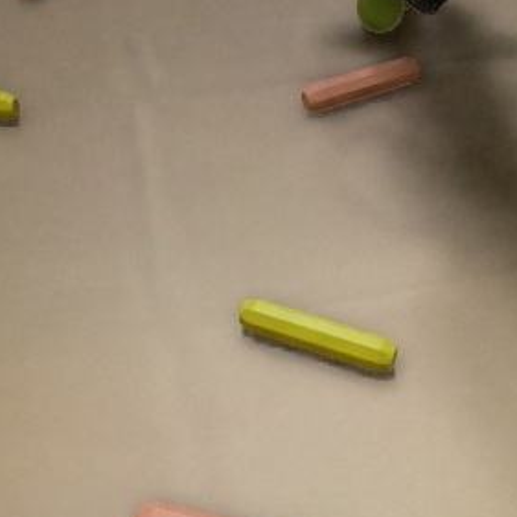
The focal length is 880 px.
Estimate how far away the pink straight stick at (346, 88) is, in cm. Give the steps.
Actual size ≈ 8.6 cm
Edge pixels: (301, 102), (419, 66)
Size in the image = sqrt((419 - 301)^2 + (102 - 66)^2) = 123 px
Distance = focal length * actual size / size in the image = 880 * 8.6 / 123 = 61.5 cm
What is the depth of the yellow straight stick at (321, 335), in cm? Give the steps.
Actual size ≈ 8.5 cm
Edge pixels: (240, 310), (395, 359)
Size in the image = sqrt((395 - 240)^2 + (359 - 310)^2) = 163 px
Distance = focal length * actual size / size in the image = 880 * 8.5 / 163 = 45.9 cm
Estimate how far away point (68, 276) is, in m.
0.489
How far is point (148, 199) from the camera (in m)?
0.529
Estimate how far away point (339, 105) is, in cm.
59.2
